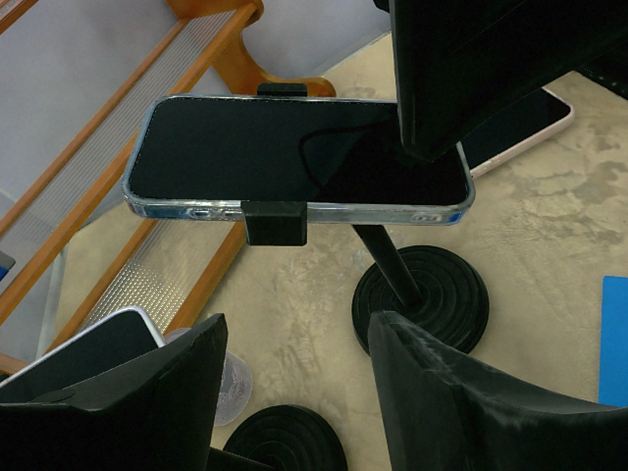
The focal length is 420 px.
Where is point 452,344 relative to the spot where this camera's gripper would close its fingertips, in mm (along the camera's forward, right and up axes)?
(178, 105, -59)

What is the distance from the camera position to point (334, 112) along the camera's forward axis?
0.693 feet

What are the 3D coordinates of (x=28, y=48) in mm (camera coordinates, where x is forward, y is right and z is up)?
(567, -383, 251)

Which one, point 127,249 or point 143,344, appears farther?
point 127,249

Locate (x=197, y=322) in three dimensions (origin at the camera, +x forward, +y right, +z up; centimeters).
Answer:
(46.7, -12.8, -9.6)

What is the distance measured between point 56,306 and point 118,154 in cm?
34.3

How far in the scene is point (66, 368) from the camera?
0.608 ft

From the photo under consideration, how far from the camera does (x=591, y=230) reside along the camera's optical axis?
0.336 metres

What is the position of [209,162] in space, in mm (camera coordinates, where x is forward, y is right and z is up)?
(186, -46, 32)

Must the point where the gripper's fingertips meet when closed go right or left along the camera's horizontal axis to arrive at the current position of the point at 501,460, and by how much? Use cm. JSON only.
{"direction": "right", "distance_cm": 2.9}

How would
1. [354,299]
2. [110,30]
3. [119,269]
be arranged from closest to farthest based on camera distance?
1. [354,299]
2. [119,269]
3. [110,30]

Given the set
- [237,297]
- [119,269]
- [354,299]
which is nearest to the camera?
[354,299]

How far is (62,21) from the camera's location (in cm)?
55.7

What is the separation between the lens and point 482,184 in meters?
0.405

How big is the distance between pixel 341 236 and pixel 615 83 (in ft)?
0.962

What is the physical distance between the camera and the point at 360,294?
373mm

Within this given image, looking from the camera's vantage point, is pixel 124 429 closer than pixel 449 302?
Yes

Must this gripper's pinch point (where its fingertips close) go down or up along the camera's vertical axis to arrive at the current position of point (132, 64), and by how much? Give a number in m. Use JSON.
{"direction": "up", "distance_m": 0.272}

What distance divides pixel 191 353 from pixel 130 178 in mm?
107

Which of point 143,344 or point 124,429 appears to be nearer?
point 124,429

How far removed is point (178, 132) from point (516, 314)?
274mm

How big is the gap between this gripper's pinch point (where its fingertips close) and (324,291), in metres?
0.281

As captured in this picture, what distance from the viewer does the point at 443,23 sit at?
10.1 centimetres

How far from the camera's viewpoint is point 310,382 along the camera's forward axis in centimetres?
36.7

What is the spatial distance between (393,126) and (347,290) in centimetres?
22.4

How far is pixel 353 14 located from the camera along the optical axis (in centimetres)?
66.6

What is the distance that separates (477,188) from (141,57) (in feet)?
1.659
